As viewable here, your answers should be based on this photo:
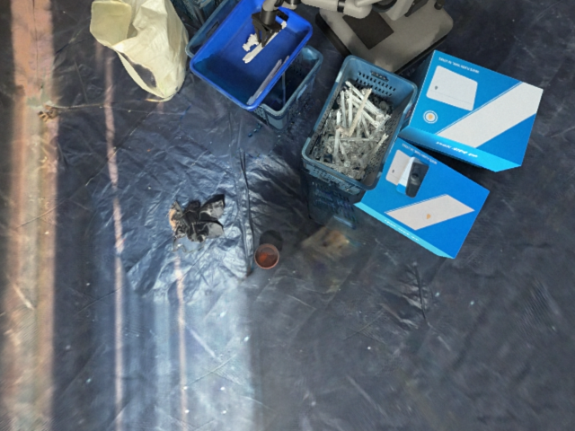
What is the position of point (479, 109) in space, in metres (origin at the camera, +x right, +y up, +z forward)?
(0.792, 0.444, 1.110)

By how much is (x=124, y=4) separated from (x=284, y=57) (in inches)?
27.37

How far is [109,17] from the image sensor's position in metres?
1.110

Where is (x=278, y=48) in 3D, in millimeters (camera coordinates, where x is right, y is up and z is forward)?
(-36, 734, 1172)

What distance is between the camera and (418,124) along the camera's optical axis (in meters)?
1.118

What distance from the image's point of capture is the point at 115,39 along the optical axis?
117.0 centimetres

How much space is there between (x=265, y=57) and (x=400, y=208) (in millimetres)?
885

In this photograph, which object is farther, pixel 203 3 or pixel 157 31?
pixel 203 3

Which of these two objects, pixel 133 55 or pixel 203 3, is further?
pixel 203 3

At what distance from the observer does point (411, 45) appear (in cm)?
121.4

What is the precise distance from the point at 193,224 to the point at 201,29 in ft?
2.811

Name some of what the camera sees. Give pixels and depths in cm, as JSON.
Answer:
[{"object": "pale yellow sack", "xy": [133, 4], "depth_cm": 123.6}, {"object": "blue carton", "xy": [454, 215], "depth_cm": 124.6}]

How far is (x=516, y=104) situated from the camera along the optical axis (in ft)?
3.639

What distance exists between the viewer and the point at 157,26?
1.106 m

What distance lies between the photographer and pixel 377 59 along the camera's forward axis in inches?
47.79

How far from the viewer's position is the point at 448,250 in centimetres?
124.4

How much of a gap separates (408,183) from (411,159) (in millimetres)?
112
